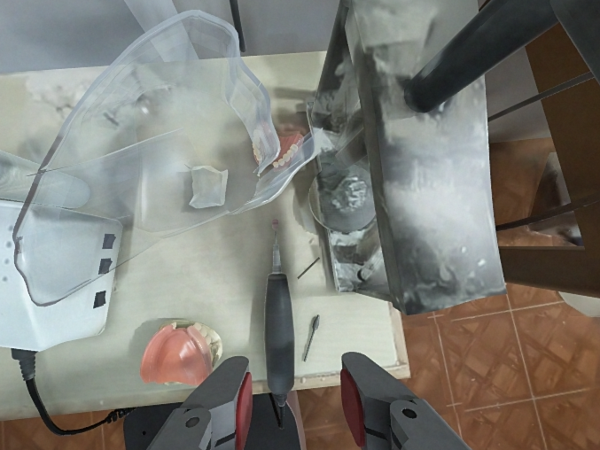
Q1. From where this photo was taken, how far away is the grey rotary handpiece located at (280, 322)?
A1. About 183 mm

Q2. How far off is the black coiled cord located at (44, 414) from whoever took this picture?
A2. About 171 mm

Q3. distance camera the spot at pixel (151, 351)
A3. About 159 mm

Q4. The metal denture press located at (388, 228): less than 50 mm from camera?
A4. No

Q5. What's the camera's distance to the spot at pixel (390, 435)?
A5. About 100 mm

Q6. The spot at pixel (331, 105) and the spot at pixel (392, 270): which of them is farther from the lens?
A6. The spot at pixel (331, 105)

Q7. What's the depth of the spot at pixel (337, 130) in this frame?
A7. About 220 mm

